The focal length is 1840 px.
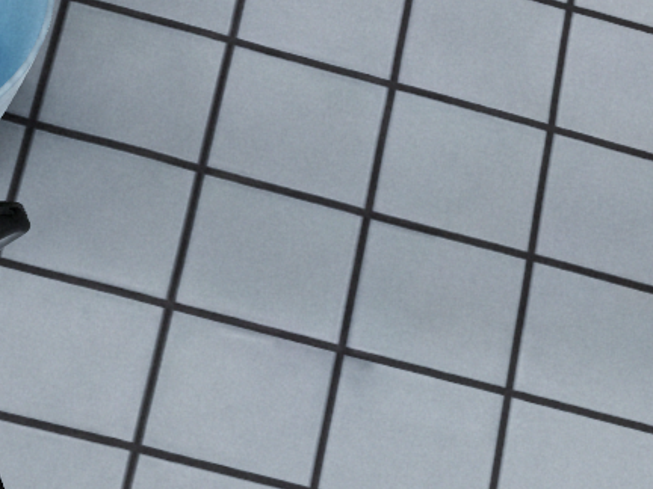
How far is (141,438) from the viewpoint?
0.476 m

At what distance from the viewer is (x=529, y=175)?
0.523 m

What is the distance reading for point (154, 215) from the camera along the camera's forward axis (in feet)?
1.619

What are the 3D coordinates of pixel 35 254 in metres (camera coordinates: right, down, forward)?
(-0.077, 0.003, 0.483)

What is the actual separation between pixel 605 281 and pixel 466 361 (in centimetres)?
4.8

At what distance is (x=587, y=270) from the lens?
0.518 meters

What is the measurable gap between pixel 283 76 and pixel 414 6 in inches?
1.83

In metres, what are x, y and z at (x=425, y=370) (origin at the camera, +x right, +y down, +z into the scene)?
(0.027, 0.034, 0.499)

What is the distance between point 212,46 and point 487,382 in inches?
4.72

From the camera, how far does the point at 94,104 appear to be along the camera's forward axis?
498 millimetres

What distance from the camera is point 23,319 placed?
0.478 m

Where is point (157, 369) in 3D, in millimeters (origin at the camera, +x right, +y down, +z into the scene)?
(-44, 33, 482)

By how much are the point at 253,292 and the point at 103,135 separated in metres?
0.059

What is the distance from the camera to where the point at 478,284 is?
510 mm

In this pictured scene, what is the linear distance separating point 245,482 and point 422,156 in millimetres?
106

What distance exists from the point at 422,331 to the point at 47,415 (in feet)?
0.341

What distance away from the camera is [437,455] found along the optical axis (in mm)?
494

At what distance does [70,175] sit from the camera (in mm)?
491
